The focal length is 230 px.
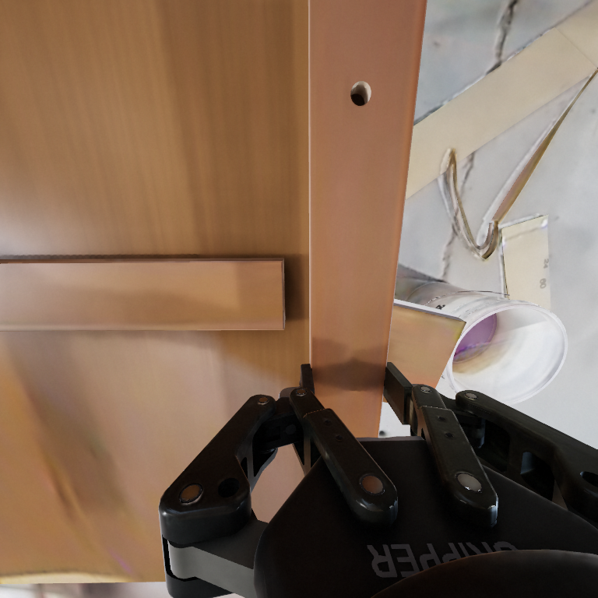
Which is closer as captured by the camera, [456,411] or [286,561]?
[286,561]

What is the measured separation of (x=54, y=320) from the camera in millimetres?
171

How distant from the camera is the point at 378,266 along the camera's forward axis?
0.129m

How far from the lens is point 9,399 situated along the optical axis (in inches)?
8.38

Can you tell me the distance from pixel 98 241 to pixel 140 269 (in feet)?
0.154

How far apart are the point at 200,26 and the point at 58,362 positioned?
27.2 cm

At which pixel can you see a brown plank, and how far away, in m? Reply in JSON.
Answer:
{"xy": [166, 282], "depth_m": 0.164}

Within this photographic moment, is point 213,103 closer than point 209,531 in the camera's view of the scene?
No

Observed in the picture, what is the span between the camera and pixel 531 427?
0.086 metres

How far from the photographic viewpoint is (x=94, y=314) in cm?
17.0

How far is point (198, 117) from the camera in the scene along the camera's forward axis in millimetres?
151

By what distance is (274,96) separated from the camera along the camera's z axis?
0.486 ft

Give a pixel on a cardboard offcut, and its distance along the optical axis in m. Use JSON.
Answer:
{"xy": [492, 93], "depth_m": 0.762}

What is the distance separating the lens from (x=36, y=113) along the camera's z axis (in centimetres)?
15.0

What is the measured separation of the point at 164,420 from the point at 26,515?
0.705ft

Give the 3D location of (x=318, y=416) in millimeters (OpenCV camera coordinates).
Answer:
(8, 45, 89)

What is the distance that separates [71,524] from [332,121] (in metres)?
0.457

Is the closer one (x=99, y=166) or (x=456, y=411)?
(x=456, y=411)

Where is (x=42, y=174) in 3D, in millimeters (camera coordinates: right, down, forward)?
(-177, -86, 160)
